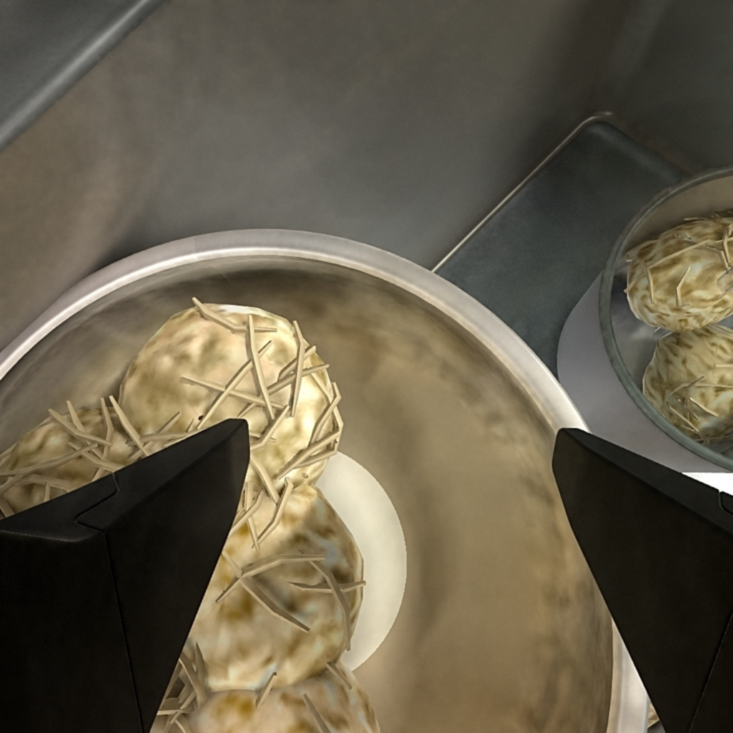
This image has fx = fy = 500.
What is the depth value of pixel <600, 121>? Answer: 16.8 in
Pixel <266, 243> to pixel <379, 264>, how far? Answer: 1.6 in
Is the camera more than 2.7 in away from pixel <266, 243>? Write 1 for yes and 0 for no. Answer: 1
Quick one: depth of pixel <77, 332>? Answer: 7.6 in
From pixel <209, 331>, how far is pixel <623, 118>? Answer: 16.3 in
What's the camera depth reading for pixel <373, 664>? Answer: 8.2 in
